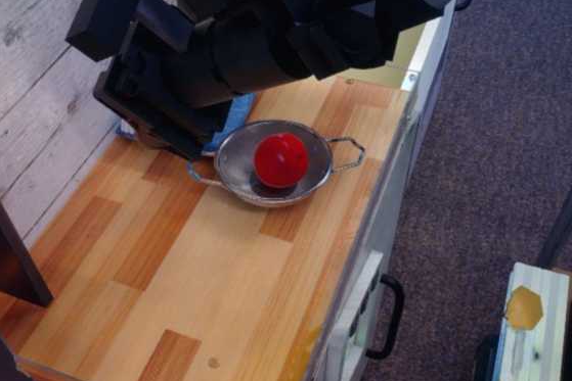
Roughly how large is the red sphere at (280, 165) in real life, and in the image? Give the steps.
Physical size ~ 4.5 cm
Endpoints: (280, 133), (280, 187)
Size in the image = 187 - 133 = 54 px
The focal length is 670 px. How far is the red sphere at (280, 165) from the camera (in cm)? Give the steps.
Depth = focal length * physical size / size in the image = 670 * 4.5 / 54 = 55.8 cm
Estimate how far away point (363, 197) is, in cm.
55.9
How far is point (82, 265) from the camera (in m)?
0.52
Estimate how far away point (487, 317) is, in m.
1.08
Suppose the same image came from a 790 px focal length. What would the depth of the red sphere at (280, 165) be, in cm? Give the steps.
Depth = focal length * physical size / size in the image = 790 * 4.5 / 54 = 65.8 cm
